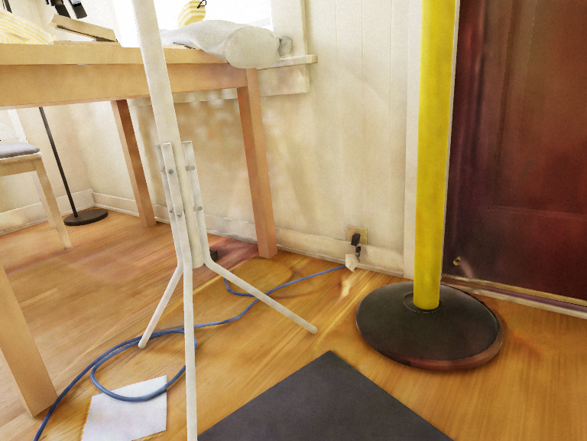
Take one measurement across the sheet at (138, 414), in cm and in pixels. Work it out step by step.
Actual span: about 17.2 cm
Edges: (87, 418), (166, 413)
Span in the image = sqrt((166 - 87)^2 + (418 - 413)^2) = 79 px
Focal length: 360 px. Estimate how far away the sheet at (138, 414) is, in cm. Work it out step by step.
Depth = focal length * actual span / span in the image = 360 * 17.2 / 79 = 78.4 cm
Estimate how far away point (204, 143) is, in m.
1.543
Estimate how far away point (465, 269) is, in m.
1.079
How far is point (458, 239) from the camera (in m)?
1.061
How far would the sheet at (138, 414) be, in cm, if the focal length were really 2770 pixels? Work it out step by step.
Depth = focal length * actual span / span in the image = 2770 * 17.2 / 79 = 603.1 cm
